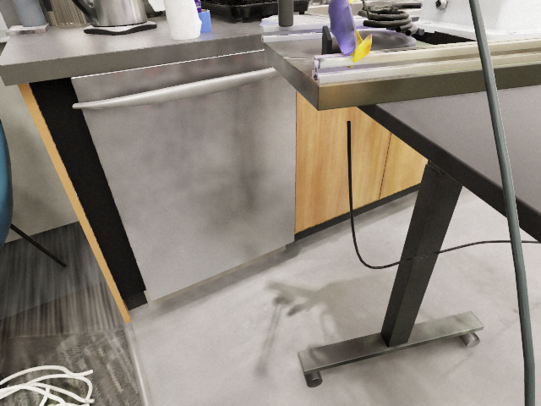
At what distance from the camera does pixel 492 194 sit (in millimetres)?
255

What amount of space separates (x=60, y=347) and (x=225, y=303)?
55.1 cm

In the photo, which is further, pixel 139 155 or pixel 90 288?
pixel 90 288

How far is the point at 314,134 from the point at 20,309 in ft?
4.08

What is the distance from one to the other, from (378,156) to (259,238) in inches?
23.59

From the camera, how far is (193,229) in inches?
41.69

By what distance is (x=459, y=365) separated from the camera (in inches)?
39.95

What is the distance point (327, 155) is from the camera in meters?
1.23

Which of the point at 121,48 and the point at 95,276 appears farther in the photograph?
the point at 95,276

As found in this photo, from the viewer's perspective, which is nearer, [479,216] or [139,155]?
[139,155]

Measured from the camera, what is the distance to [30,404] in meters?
0.96

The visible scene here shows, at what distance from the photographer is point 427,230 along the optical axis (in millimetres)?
742

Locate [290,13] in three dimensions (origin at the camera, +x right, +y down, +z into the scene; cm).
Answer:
(3.3, -31.5, 55.9)

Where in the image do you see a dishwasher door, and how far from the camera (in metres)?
[232,165], 1.013 metres

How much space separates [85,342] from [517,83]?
4.299 feet

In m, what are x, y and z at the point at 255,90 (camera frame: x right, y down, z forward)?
(-0.041, -0.313, 0.933)

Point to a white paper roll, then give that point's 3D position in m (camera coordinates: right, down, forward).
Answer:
(188,18), at (-0.196, -0.439, 0.800)

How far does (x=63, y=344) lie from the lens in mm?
1115

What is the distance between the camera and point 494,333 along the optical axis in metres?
1.10
